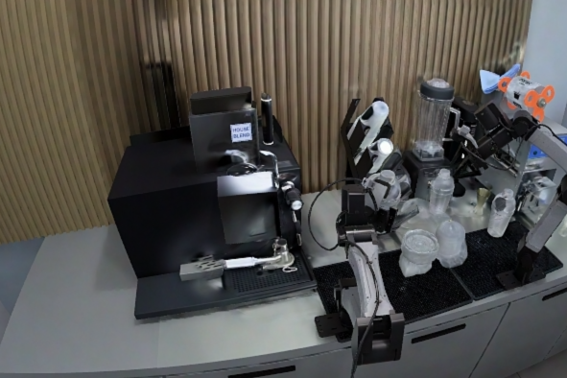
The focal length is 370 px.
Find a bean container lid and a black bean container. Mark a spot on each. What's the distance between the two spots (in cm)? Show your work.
Bean container lid: at (243, 100), depth ≈ 94.4 cm
Black bean container: at (230, 138), depth ≈ 98.9 cm
Difference in the image plane ≈ 10.4 cm
Depth difference = 98.9 − 94.4 = 4.5 cm
Distance = √(difference in the image plane² + depth difference²) = √(10.4² + 4.5²) = 11.3 cm
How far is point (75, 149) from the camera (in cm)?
116.3
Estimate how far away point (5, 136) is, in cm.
103.2
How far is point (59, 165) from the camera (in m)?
1.17
